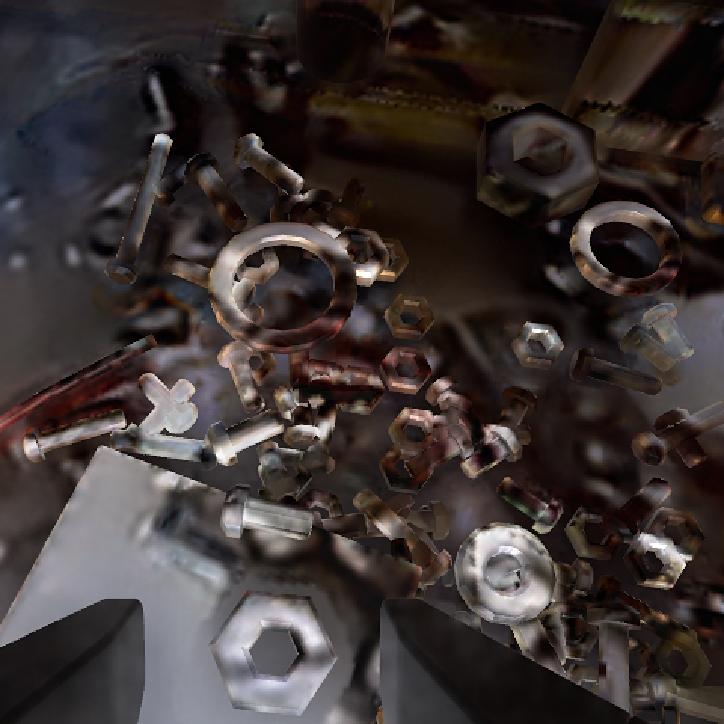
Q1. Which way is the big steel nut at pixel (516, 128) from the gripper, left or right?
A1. That's right.

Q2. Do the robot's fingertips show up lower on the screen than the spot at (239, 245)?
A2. Yes.

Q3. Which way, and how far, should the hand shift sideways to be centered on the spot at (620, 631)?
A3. For the spot at (620, 631): 2 inches to the right.

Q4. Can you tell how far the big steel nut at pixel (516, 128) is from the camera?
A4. 5 inches from the camera.

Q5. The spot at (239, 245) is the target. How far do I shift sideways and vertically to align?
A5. Needs 0 inches to the left and 2 inches up to point at the spot at (239, 245).

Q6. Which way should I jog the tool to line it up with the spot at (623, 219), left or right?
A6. Right, I think.

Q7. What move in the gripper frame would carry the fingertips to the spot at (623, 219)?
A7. In the end effector's frame, the offset from the fingertips to the spot at (623, 219) is 2 inches to the right, 2 inches up and 2 inches forward.

